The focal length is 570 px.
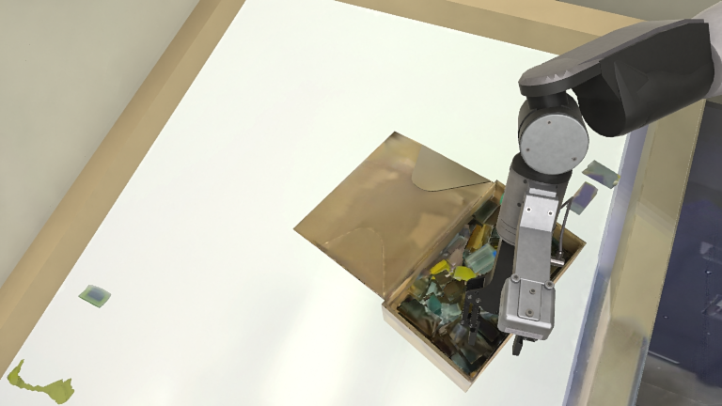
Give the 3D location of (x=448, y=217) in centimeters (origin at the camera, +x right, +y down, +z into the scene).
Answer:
(12.0, 2.0, 77.2)

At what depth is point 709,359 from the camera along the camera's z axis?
4.597 ft

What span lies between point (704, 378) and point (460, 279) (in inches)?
42.73

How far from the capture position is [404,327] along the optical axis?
0.72 metres

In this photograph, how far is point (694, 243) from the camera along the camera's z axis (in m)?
1.19

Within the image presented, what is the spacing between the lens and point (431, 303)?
2.441 ft

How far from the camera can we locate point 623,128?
0.53 m

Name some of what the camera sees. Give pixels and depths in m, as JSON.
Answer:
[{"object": "brown cardboard box", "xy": [381, 213], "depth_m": 0.806}, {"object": "olive-green plastic scrap", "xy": [55, 394], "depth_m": 0.777}]

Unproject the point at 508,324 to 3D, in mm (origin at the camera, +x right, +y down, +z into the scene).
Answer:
(124, 102, 476)

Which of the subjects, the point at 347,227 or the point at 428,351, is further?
the point at 347,227

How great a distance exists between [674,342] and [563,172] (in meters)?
1.14

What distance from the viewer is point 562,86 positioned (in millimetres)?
485

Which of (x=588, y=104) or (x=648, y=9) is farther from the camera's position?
(x=648, y=9)

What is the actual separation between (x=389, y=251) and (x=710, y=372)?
113.7 cm

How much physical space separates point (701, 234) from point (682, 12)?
0.85 metres

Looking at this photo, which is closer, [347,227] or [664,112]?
[664,112]

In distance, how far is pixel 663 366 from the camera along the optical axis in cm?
148.4

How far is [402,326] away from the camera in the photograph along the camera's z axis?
0.72 m
